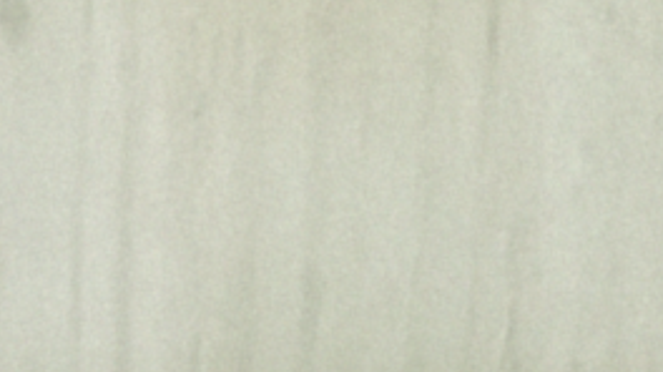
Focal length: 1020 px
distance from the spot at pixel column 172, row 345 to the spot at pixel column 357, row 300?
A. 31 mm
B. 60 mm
A

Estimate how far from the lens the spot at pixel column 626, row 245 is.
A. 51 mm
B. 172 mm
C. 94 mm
B

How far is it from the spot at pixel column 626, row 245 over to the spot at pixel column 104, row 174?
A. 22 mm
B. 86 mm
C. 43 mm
B

